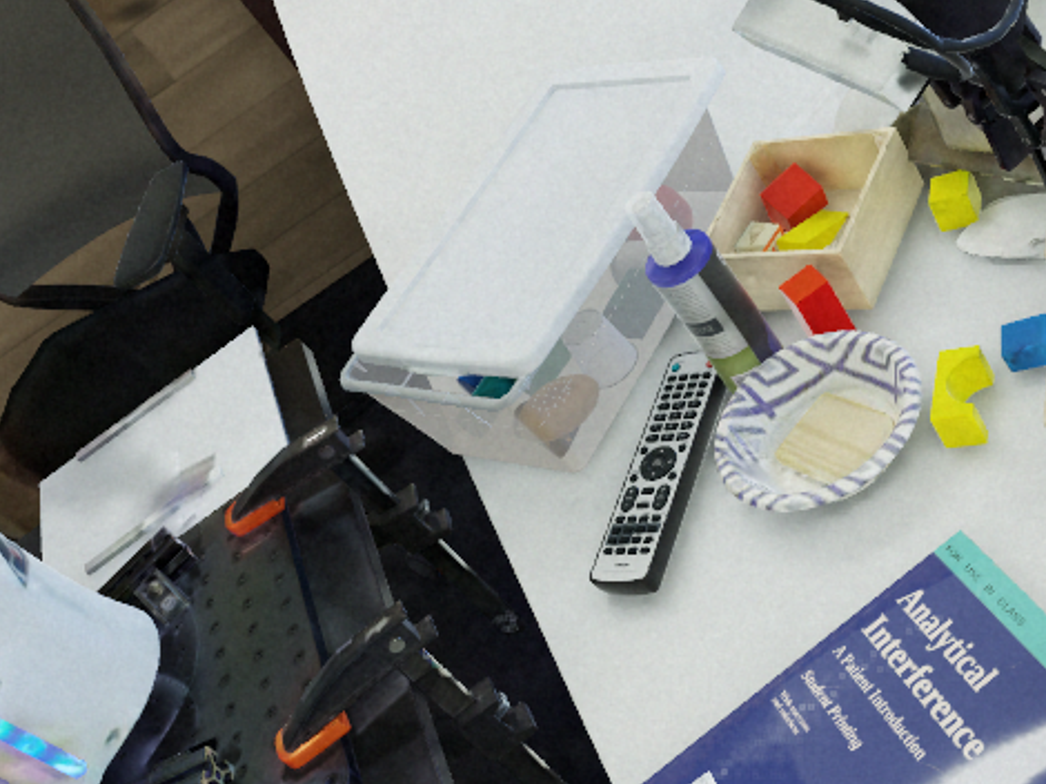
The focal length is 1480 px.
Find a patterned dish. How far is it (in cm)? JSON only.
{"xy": [846, 373], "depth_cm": 103.9}
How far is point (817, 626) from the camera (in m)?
0.918
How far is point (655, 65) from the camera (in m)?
1.247
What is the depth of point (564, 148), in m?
1.237
